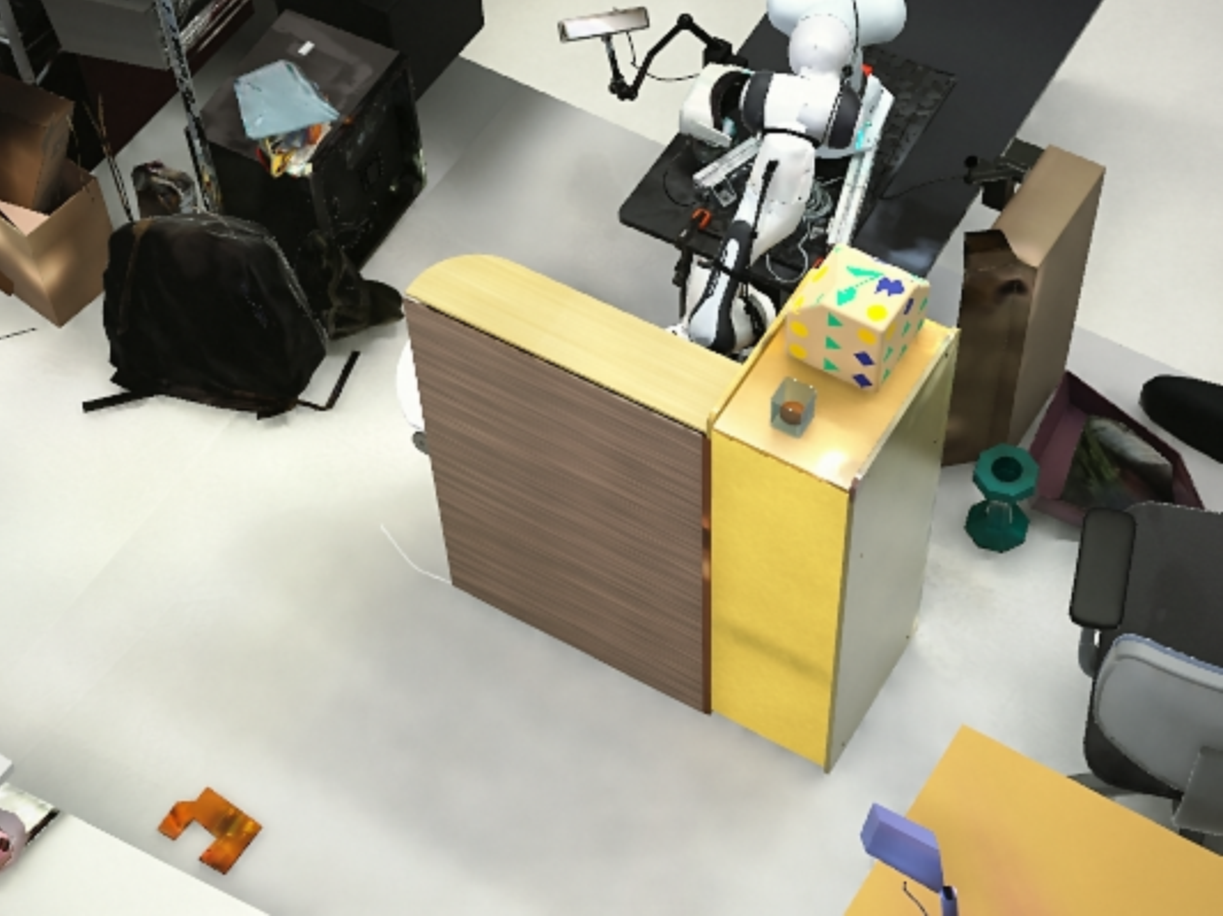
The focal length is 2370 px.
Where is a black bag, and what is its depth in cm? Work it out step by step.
Location: (221, 324)
Endpoints: (220, 408), (227, 216)
Size in the image = sqrt((227 - 220)**2 + (408 - 216)**2) = 192 px
True size ~ 44.0 cm
Distance from the camera = focal length * true size / size in the image = 2370 * 44.0 / 192 = 543.1 cm
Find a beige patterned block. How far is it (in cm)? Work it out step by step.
Location: (873, 322)
Endpoints: (829, 373), (880, 261)
Size in the image = sqrt((880 - 829)**2 + (373 - 261)**2) = 123 px
True size ~ 20.9 cm
Distance from the camera = focal length * true size / size in the image = 2370 * 20.9 / 123 = 402.7 cm
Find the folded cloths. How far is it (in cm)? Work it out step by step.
Location: (274, 106)
Endpoints: (260, 69), (311, 158)
Size in the image = sqrt((311 - 260)**2 + (158 - 69)**2) = 103 px
True size ~ 22.7 cm
Distance from the camera = focal length * true size / size in the image = 2370 * 22.7 / 103 = 522.3 cm
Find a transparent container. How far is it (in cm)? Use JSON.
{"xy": [808, 396], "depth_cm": 396.2}
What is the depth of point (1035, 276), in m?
4.575
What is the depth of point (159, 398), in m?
5.400
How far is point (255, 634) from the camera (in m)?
5.019
